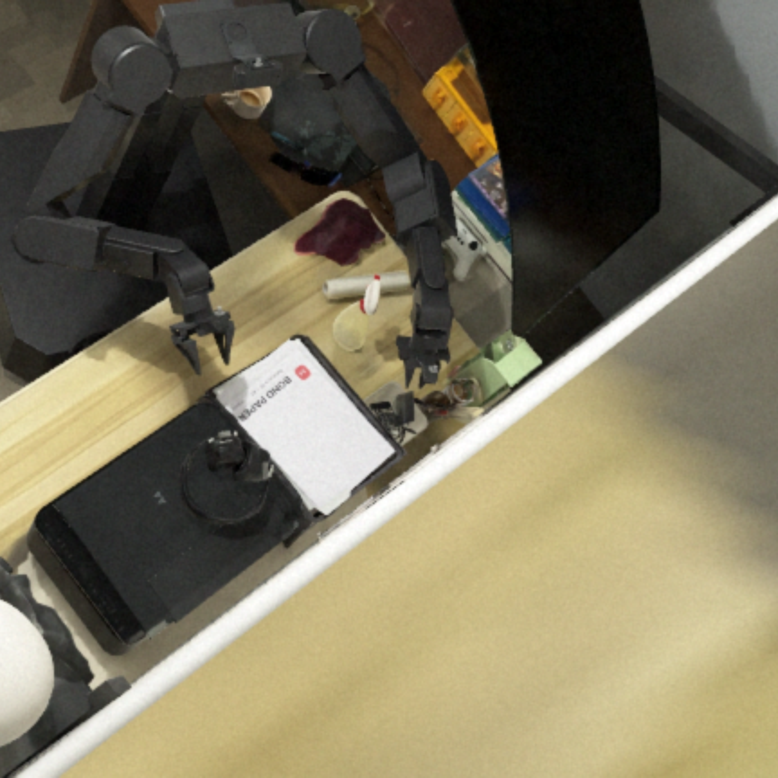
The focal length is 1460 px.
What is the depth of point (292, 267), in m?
3.22
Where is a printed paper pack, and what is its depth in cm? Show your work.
Location: (316, 451)
Edges: (261, 377), (359, 482)
Apparent span = sqrt((359 - 261)**2 + (482 - 377)**2) = 144 px
Actual span ~ 28.8 cm
Depth = focal length * actual span / apparent span = 1460 * 28.8 / 144 = 292.0 cm
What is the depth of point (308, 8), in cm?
353.2
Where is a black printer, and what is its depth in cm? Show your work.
Location: (139, 519)
Edges: (110, 461), (210, 597)
Apparent span = sqrt((210 - 110)**2 + (597 - 461)**2) = 169 px
Actual span ~ 31.8 cm
Depth = focal length * actual span / apparent span = 1460 * 31.8 / 169 = 274.7 cm
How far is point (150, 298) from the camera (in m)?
3.64
